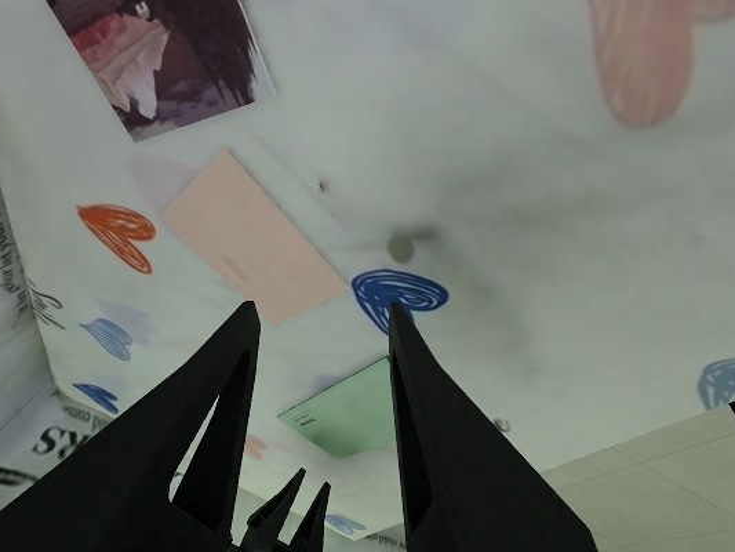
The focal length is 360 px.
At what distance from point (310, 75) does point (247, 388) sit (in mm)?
180

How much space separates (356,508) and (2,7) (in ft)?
2.33

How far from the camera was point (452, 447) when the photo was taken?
0.213ft

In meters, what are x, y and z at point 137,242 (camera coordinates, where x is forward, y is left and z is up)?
(0.329, 0.219, 0.032)

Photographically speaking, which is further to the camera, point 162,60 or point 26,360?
point 26,360

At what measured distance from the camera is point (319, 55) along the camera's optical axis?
20.0cm

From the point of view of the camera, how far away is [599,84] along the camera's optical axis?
0.18m

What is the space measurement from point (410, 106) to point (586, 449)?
354 mm

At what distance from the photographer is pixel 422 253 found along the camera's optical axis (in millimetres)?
262

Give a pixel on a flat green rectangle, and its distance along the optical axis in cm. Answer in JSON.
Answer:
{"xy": [344, 432], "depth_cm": 43.2}

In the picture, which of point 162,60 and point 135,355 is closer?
point 162,60

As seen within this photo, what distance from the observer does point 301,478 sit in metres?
0.38

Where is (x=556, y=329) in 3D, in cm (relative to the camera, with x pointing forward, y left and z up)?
(27.5, -14.2, -4.0)

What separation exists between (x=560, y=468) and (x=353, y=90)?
6.460 feet

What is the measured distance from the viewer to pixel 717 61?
16.5 cm

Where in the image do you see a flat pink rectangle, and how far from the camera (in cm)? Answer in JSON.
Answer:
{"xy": [265, 244], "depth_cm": 29.0}

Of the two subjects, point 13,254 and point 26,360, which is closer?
point 13,254

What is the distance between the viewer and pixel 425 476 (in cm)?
10.0

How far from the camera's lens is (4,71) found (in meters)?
0.25
